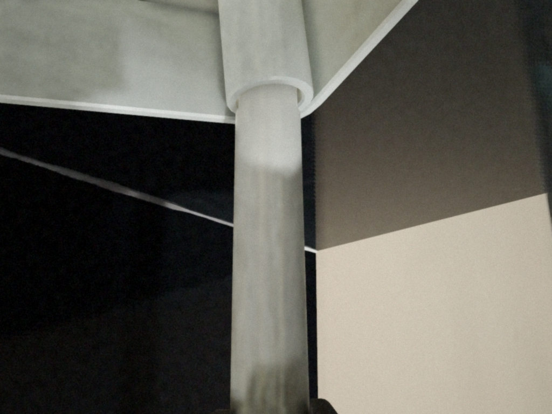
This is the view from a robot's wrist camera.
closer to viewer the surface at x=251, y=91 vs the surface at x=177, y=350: The surface at x=251, y=91
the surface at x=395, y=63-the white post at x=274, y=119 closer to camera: The white post at x=274, y=119
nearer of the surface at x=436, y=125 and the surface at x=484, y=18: The surface at x=484, y=18
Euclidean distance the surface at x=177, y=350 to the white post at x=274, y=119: 18.6cm
